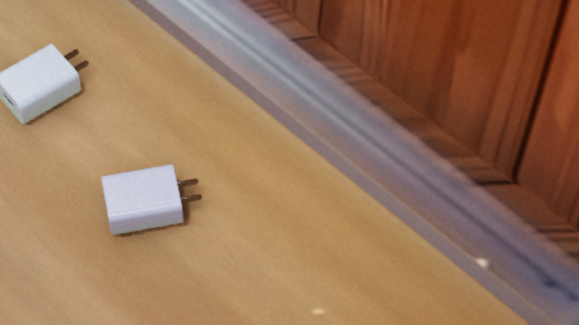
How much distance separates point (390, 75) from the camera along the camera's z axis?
3.261 feet

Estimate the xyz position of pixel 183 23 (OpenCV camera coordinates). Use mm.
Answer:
(-80, -105, 1040)

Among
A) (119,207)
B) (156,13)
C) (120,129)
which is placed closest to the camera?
(119,207)

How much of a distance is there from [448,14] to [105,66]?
9.83 inches

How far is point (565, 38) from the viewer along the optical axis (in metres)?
0.826

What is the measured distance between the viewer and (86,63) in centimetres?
96.4

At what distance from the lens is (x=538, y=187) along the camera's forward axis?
3.094 feet

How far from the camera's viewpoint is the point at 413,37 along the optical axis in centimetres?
94.3

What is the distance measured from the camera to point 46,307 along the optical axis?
2.851 ft

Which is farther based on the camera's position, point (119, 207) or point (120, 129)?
point (120, 129)

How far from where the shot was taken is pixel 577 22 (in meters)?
0.809

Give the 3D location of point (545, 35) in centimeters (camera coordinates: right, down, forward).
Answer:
(15.4, -7.7, 83.8)

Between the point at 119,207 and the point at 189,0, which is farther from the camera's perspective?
the point at 189,0

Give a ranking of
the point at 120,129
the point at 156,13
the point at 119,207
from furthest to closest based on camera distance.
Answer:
1. the point at 156,13
2. the point at 120,129
3. the point at 119,207

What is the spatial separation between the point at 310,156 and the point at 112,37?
17.5 cm

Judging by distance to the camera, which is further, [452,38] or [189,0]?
[189,0]

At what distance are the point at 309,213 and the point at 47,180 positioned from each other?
6.96 inches

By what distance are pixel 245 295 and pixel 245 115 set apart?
14.2cm

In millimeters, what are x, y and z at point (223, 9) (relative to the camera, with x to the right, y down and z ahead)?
(-50, -116, 1049)

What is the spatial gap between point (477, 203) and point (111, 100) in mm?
263

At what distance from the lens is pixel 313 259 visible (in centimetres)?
89.3

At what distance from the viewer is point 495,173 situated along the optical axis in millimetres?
966

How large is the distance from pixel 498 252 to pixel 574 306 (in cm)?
6.1
